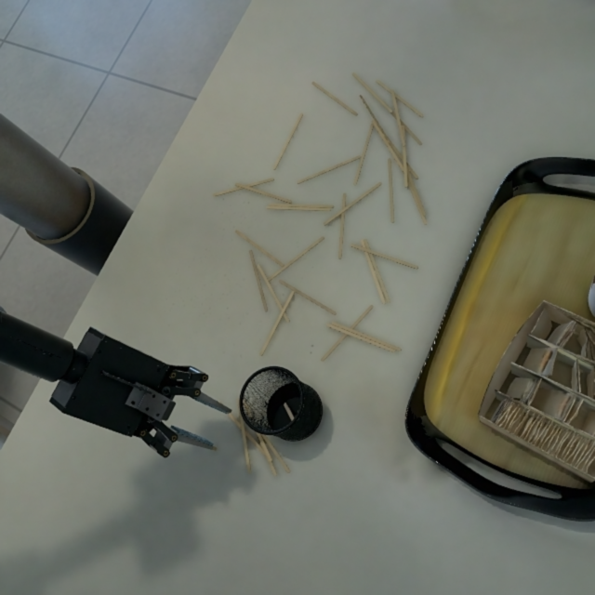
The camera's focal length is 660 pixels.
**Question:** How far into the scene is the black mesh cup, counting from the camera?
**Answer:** About 878 millimetres from the camera.

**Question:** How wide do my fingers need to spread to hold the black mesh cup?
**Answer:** Best guess: 84 millimetres.

